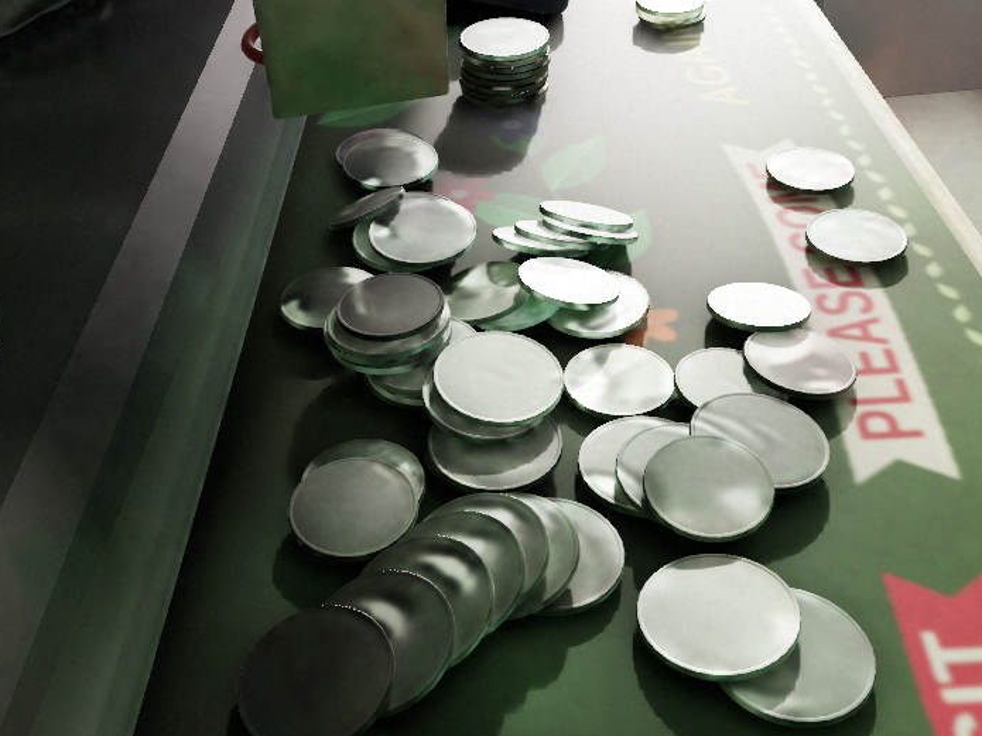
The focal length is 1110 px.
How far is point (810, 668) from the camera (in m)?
0.166
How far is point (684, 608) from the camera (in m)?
0.175
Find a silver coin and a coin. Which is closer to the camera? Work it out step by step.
Silver coin: pixel (791, 360), depth ≈ 21.7 cm
Coin: pixel (328, 502), depth ≈ 19.5 cm
Comparison: 19.5 < 21.7
Closer to the camera: coin
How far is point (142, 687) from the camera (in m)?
0.165
